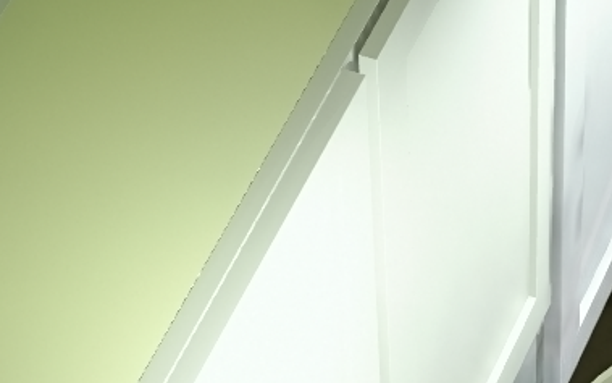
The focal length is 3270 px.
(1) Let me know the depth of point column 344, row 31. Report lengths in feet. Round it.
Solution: 8 feet
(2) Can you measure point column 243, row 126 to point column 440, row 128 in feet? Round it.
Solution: 1 foot
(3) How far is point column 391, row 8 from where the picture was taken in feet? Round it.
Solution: 8 feet
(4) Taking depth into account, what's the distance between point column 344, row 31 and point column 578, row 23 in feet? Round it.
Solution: 2 feet
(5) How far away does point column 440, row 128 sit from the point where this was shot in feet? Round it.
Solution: 9 feet
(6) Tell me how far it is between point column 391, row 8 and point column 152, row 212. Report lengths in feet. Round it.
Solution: 1 foot
